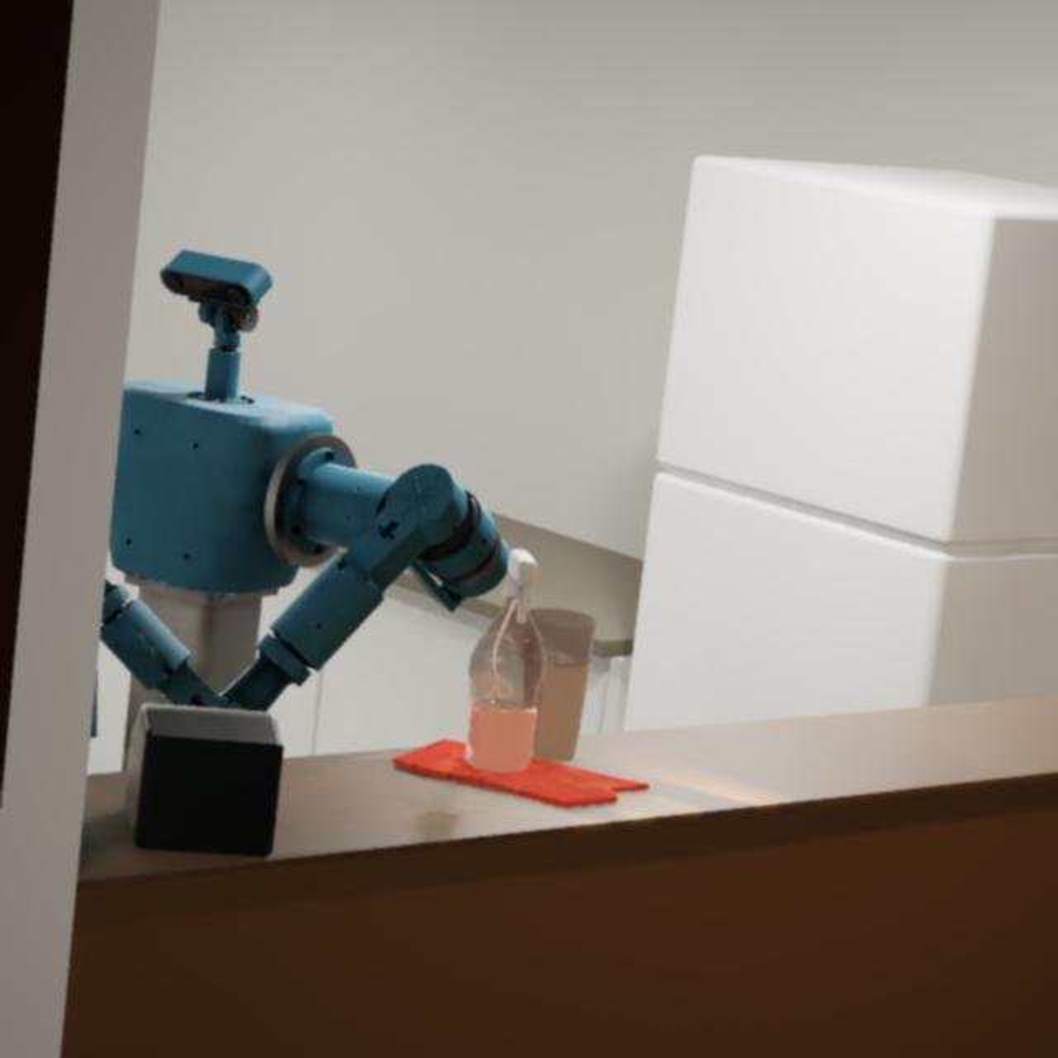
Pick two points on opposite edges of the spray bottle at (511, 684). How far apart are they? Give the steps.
Real span ~ 7.5 cm
Opposite edges: (471, 678), (537, 689)
Span in the image = sqrt((537 - 471)**2 + (689 - 678)**2) = 67 px
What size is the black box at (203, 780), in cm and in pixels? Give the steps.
Real span ~ 15.0 cm
Opposite edges: (198, 852), (209, 707)
Span in the image = sqrt((209 - 198)**2 + (852 - 707)**2) = 145 px
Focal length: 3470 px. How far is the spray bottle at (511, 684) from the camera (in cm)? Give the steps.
Depth = focal length * real span / span in the image = 3470 * 7.5 / 67 = 388.4 cm
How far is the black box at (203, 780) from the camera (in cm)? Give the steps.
Depth = focal length * real span / span in the image = 3470 * 15.0 / 145 = 359.0 cm
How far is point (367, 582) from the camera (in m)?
4.257
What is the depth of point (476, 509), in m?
4.333
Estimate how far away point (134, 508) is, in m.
4.529
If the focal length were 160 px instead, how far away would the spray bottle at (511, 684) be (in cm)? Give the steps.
Depth = focal length * real span / span in the image = 160 * 7.5 / 67 = 17.9 cm
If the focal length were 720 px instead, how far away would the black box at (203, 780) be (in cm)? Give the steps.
Depth = focal length * real span / span in the image = 720 * 15.0 / 145 = 74.5 cm
